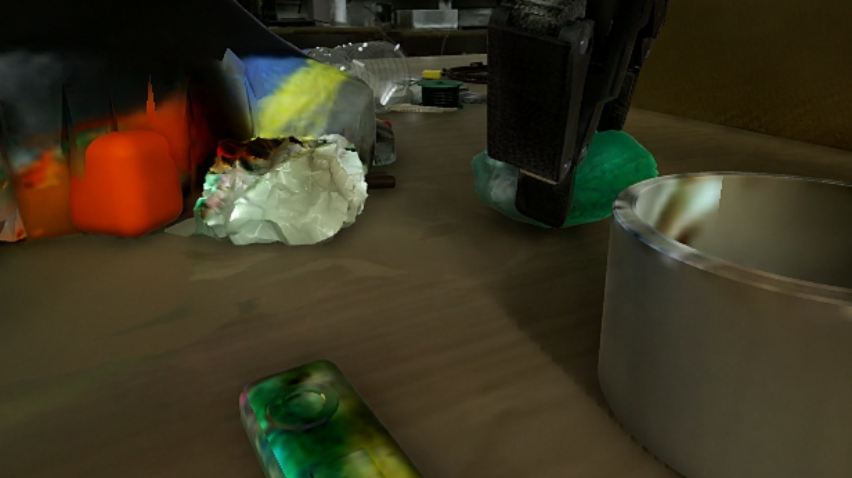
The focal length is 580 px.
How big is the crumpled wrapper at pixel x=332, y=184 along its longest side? 7.7cm.
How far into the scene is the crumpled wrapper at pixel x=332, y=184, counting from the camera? 27.7cm.
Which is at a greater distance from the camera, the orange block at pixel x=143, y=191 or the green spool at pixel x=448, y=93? The green spool.
